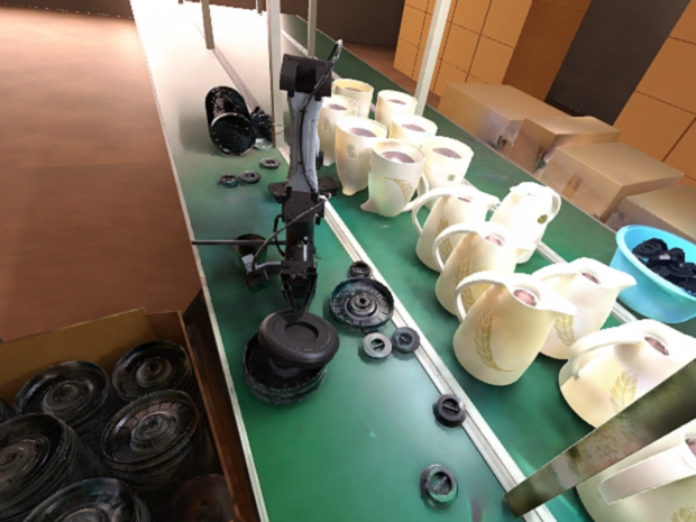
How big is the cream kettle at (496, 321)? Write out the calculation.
Physical size ~ 21.6 cm
Endpoints: (460, 362), (536, 277)
Size in pixels = sqrt((536 - 460)**2 + (362 - 277)**2) = 114 px
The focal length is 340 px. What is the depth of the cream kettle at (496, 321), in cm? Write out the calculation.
Depth = focal length * physical size / size in pixels = 340 * 21.6 / 114 = 64.4 cm
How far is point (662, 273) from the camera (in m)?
0.86
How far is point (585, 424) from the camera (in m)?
0.65
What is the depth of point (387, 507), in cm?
48.6
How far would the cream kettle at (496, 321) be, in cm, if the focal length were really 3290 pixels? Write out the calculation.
Depth = focal length * physical size / size in pixels = 3290 * 21.6 / 114 = 623.4 cm
